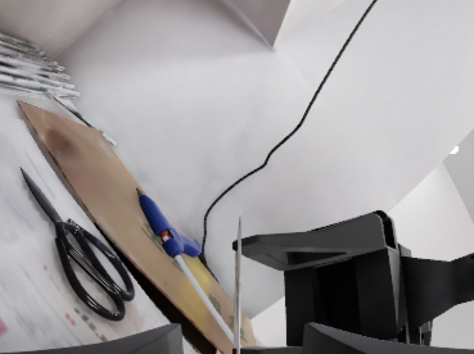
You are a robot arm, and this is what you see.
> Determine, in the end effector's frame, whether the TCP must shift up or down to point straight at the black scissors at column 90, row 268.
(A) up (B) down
(B) down
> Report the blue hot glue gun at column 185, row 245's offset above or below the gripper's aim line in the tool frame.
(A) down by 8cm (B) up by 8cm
(A) down by 8cm
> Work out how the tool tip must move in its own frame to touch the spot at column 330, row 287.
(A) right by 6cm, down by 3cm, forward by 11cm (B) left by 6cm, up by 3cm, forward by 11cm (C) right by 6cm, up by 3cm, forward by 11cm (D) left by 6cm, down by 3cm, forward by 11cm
(A) right by 6cm, down by 3cm, forward by 11cm
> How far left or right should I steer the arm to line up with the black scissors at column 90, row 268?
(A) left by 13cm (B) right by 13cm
(A) left by 13cm
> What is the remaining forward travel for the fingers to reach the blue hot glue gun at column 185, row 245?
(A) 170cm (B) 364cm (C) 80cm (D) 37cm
(D) 37cm
